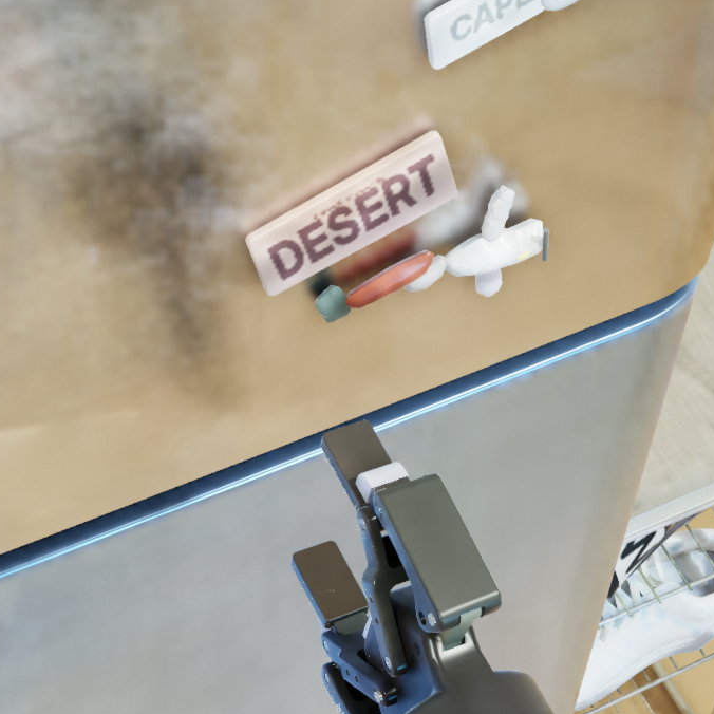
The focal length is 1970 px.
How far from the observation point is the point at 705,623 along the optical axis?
1.90 metres

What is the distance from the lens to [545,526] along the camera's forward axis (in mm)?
1089

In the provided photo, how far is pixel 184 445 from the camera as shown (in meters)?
0.85

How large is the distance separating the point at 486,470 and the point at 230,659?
0.17 meters

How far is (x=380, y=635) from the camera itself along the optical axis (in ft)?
2.55

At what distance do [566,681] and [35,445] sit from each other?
59.0 cm

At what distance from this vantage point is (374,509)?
0.77 metres

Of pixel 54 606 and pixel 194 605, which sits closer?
pixel 54 606

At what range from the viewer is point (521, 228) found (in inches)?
32.55

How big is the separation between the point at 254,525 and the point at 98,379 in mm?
174

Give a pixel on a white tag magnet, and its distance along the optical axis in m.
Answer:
(475, 7), 0.704 m

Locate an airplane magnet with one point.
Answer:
(331, 303)

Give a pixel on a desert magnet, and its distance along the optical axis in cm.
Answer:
(432, 185), 77.7 cm

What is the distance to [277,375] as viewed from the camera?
2.769 ft

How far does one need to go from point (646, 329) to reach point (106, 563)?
28.5cm

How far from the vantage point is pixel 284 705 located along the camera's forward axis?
43.86 inches

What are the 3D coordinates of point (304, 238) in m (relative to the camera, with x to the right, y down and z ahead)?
(-0.020, -0.046, 0.766)

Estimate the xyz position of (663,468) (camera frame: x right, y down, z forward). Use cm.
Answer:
(24.5, 8.9, 157.5)

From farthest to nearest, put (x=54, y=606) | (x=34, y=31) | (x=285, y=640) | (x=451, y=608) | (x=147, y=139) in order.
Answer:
(x=285, y=640) > (x=54, y=606) > (x=451, y=608) > (x=147, y=139) > (x=34, y=31)

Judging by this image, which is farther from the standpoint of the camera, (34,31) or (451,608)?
(451,608)
